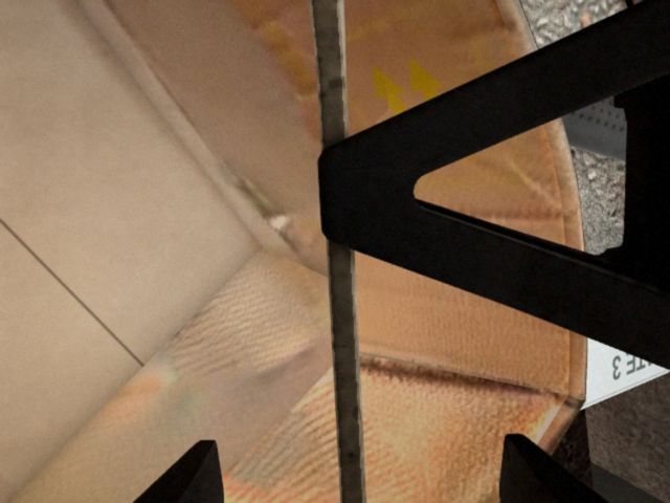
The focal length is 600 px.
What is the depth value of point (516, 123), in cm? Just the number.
8.7
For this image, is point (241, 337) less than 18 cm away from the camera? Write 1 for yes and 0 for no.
0
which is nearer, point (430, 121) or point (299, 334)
point (430, 121)
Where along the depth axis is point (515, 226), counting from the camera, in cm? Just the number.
24.0
